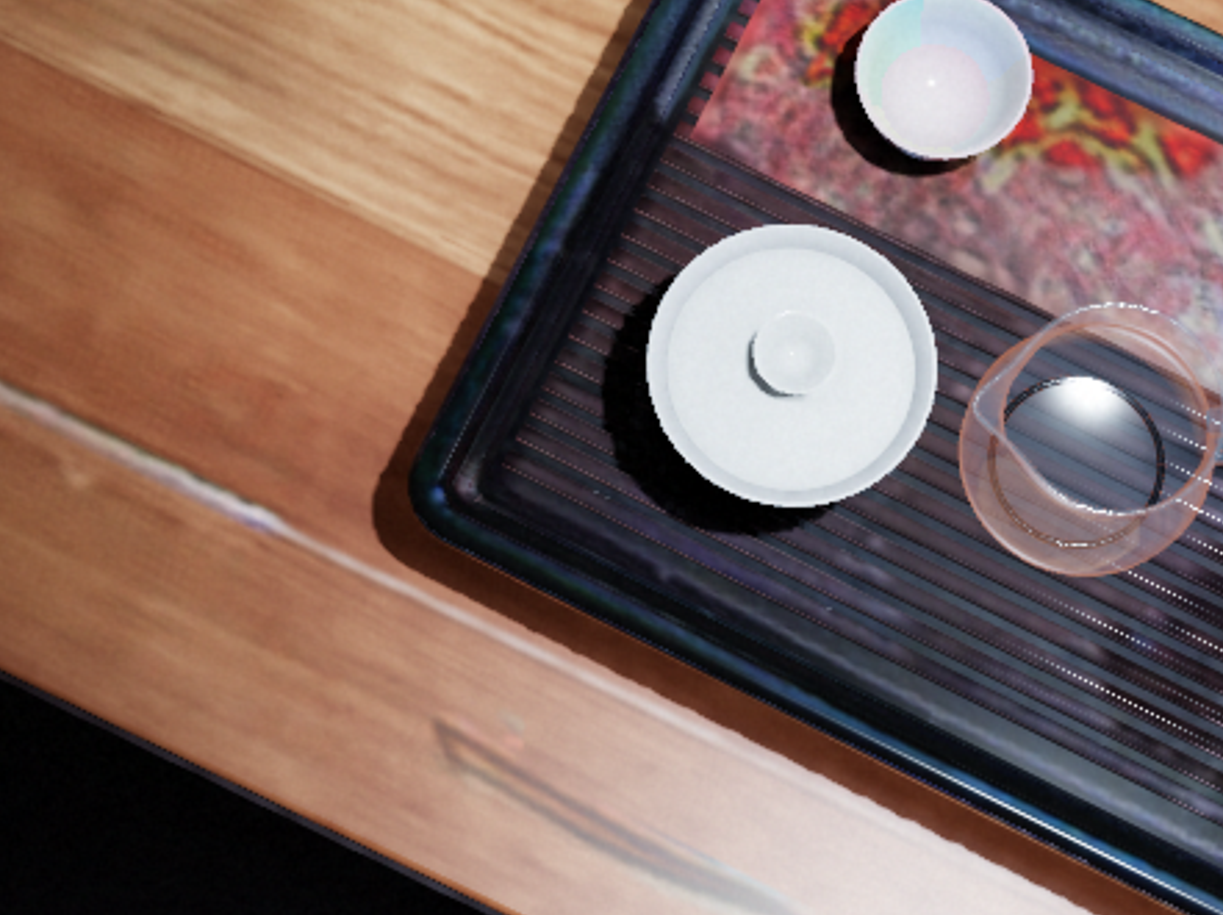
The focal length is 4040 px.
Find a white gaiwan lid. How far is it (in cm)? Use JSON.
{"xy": [752, 389], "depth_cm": 123.5}
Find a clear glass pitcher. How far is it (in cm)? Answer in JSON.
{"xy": [1132, 445], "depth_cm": 129.4}
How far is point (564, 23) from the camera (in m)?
1.376
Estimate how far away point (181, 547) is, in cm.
134.0
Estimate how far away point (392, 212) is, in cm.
136.3
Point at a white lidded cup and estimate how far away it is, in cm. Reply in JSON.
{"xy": [886, 278], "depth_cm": 125.1}
